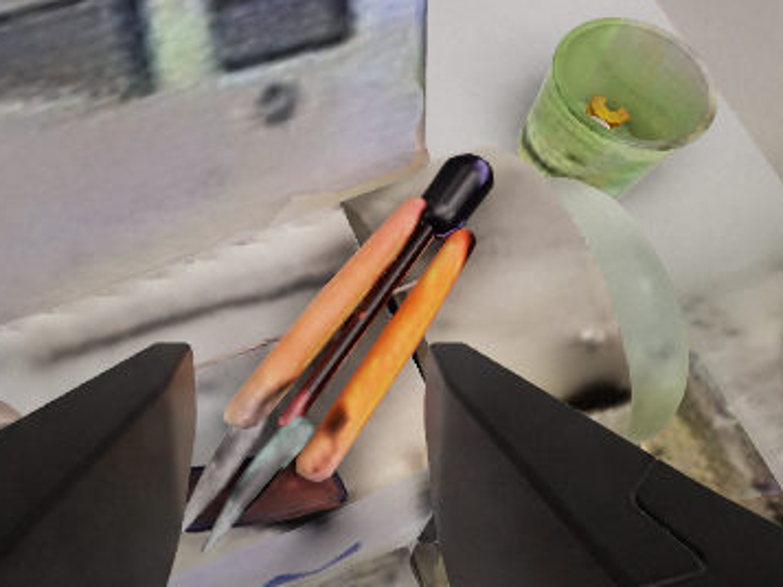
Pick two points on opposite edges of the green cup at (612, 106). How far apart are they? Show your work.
True size ~ 7.5 cm
Edges: (546, 78), (692, 141)
Apparent size = sqrt((692 - 546)**2 + (141 - 78)**2) = 159 px
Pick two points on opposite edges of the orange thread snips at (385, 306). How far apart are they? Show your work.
True size ~ 9.8 cm
Edges: (217, 517), (493, 172)
Apparent size = sqrt((493 - 217)**2 + (517 - 172)**2) = 442 px
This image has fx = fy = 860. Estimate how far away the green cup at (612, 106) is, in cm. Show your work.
Distance = focal length * true size / apparent size = 860 * 7.5 / 159 = 40.6 cm
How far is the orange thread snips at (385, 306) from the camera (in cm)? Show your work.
Distance = focal length * true size / apparent size = 860 * 9.8 / 442 = 19.1 cm
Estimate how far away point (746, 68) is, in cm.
49.2
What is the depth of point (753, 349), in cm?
42.7
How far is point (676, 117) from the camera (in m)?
0.435
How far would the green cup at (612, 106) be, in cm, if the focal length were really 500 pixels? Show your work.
Distance = focal length * true size / apparent size = 500 * 7.5 / 159 = 23.6 cm
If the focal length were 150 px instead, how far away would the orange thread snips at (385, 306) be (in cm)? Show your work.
Distance = focal length * true size / apparent size = 150 * 9.8 / 442 = 3.3 cm
